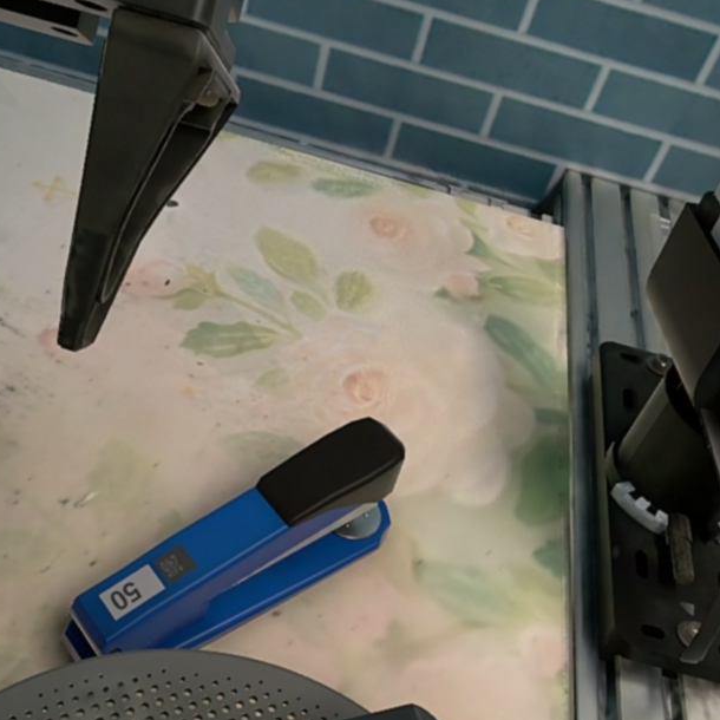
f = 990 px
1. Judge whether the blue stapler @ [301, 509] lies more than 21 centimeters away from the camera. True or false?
true
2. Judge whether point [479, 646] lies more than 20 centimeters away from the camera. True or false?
true
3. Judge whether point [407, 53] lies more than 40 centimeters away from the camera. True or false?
true
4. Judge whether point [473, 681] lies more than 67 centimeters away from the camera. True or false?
false
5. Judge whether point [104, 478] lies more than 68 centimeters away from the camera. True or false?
false
